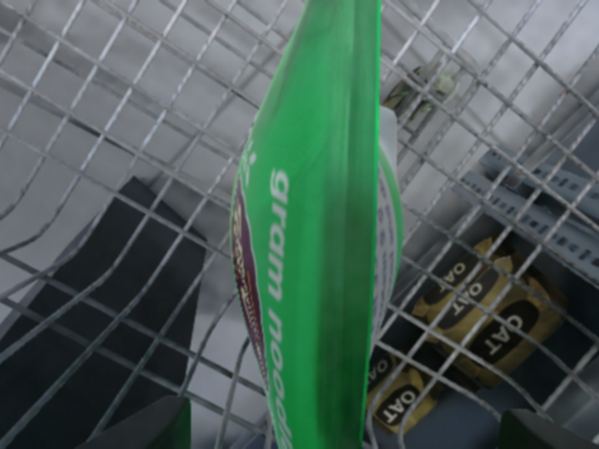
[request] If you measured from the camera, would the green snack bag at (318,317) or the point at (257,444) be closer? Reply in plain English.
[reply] Closer: the green snack bag at (318,317)
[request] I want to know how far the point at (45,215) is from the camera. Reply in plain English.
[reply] Around 34 inches.
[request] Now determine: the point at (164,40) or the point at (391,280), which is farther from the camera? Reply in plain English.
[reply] I think the point at (164,40).
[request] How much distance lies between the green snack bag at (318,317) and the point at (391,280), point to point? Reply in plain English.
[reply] Best guess: 4 inches.
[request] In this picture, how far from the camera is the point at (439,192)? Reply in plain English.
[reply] Depth: 15 inches.
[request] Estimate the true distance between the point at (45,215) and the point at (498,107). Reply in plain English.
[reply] My estimate is 26 inches.
